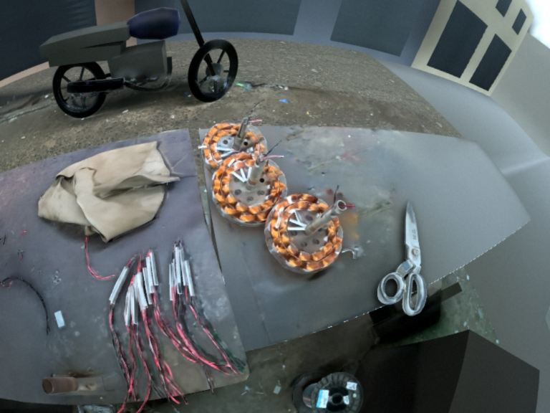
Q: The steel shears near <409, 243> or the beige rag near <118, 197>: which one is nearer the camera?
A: the beige rag
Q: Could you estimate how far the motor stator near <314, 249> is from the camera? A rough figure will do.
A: approx. 36 centimetres
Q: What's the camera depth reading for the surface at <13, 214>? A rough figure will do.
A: approx. 28 centimetres
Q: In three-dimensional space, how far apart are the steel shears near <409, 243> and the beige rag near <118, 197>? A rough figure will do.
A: approx. 50 centimetres
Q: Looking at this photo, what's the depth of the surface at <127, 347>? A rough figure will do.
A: approx. 23 centimetres
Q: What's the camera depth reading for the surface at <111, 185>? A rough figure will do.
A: approx. 31 centimetres
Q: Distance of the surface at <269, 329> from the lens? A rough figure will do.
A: approx. 31 centimetres
